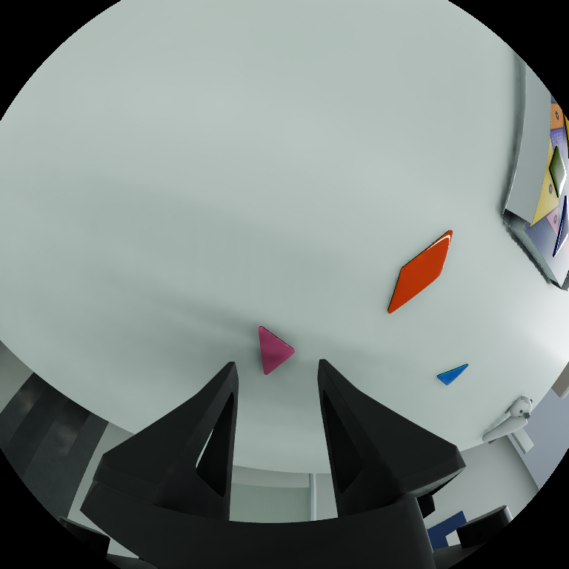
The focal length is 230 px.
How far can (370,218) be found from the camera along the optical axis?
0.339 ft

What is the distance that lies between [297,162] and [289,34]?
0.075 meters

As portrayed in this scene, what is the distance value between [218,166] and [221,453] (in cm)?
12.5

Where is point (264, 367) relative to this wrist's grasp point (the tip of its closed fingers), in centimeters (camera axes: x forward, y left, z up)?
(2.9, 0.9, -1.0)

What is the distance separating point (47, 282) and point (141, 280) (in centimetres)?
10.4

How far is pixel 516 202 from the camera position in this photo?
85 millimetres

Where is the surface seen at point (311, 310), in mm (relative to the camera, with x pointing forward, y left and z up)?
(122, -15, -14)

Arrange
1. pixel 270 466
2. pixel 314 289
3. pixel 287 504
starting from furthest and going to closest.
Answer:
pixel 287 504 → pixel 270 466 → pixel 314 289

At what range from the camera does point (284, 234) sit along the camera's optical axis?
105mm

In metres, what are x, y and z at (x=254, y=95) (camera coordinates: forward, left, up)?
(0.078, 0.014, 0.087)

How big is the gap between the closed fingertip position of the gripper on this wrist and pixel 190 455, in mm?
65

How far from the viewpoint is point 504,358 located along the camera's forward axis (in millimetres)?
164

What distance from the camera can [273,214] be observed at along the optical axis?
10.1 centimetres

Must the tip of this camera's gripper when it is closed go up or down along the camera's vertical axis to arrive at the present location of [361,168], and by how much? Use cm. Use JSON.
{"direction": "up", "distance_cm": 9.7}

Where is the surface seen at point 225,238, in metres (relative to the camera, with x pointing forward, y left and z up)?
(0.105, 0.028, 0.022)

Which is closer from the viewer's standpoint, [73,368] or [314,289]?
[314,289]

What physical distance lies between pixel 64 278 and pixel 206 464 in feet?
0.501

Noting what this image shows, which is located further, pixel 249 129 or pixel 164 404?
pixel 164 404

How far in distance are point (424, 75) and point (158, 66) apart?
14.4 cm

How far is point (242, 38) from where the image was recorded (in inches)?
2.46

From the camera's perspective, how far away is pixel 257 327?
125 millimetres

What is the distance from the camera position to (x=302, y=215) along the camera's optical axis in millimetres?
102

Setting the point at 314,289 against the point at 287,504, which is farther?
the point at 287,504

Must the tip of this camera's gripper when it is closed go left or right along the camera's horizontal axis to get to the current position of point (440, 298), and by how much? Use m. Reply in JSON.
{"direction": "right", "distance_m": 0.106}

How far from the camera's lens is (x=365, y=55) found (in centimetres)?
6.7

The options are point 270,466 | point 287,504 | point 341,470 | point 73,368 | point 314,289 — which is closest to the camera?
point 341,470

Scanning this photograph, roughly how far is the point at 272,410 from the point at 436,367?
139 millimetres
